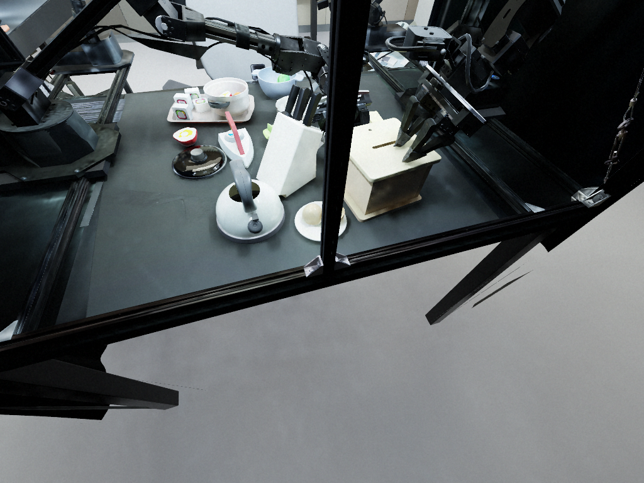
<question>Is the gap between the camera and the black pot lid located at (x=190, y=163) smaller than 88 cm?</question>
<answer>Yes.</answer>
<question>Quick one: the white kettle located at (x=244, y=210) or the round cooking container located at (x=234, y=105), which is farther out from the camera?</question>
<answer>round cooking container</answer>
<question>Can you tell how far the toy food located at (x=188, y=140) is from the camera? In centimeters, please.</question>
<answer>60.5</answer>
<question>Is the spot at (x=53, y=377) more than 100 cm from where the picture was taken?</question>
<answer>No.</answer>
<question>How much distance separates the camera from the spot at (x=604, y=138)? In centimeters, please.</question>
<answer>51.5</answer>
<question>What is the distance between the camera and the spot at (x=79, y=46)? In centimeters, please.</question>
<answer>81.5</answer>
